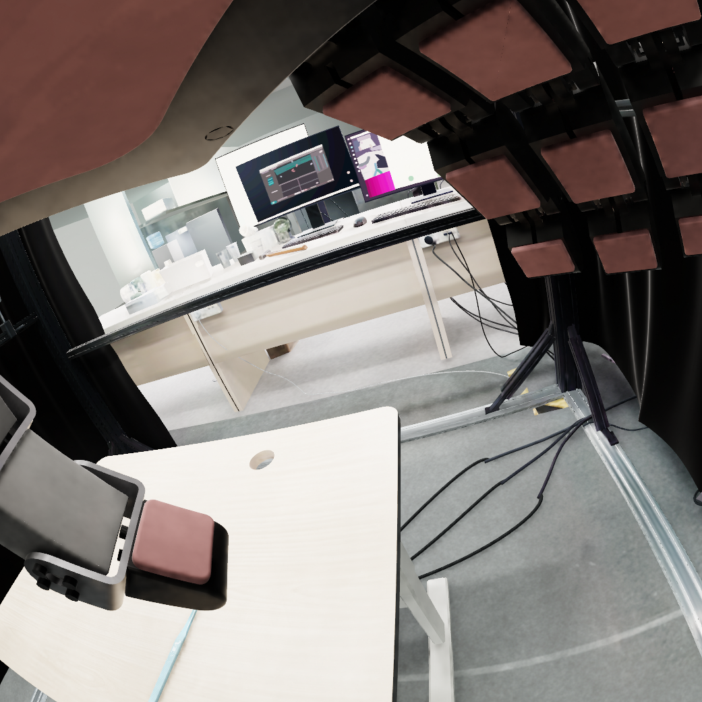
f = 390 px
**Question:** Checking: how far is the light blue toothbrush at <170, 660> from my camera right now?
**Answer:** 34.2 cm

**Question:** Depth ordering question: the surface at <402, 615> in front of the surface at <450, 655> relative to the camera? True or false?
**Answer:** False

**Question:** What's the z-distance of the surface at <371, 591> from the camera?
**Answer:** 38.5 cm

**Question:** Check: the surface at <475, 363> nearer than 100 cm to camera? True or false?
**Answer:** False

